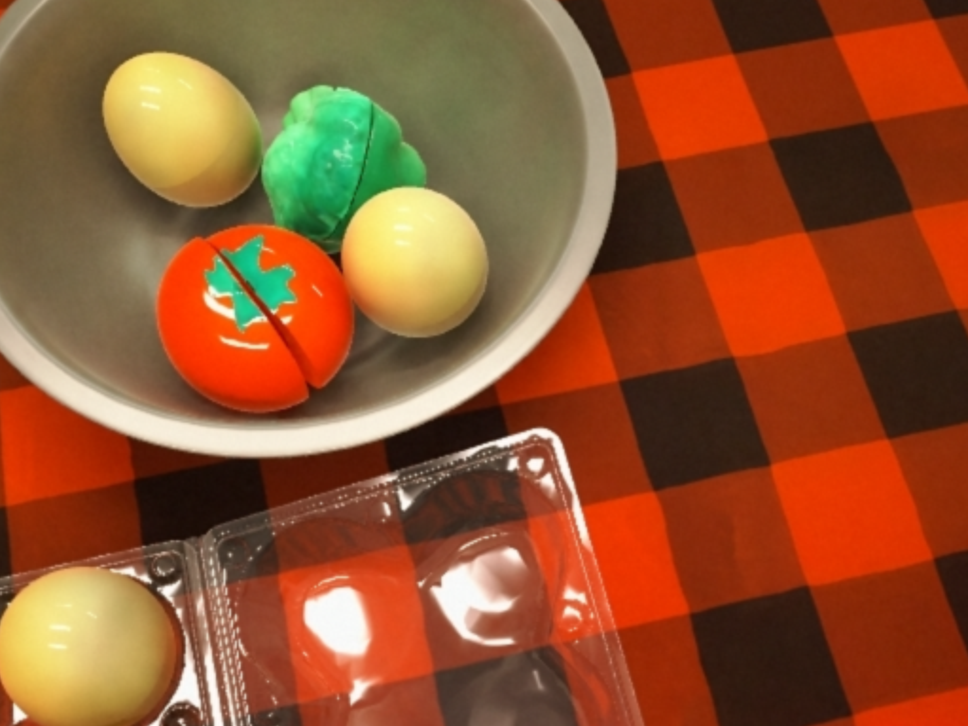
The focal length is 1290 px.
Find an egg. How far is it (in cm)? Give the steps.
Position in the image: (99, 668)
Endpoints: (23, 589), (147, 713)
Size in pixels = √((147 − 23)² + (713 − 589)²) = 175 px
Actual size ≈ 4.8 cm
Depth = focal length × actual size / size in pixels = 1290 × 4.8 / 175 = 35.4 cm
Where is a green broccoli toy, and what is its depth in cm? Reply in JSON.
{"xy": [328, 139], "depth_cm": 40.8}
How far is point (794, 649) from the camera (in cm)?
39.1
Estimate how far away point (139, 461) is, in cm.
41.4
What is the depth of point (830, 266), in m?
0.448
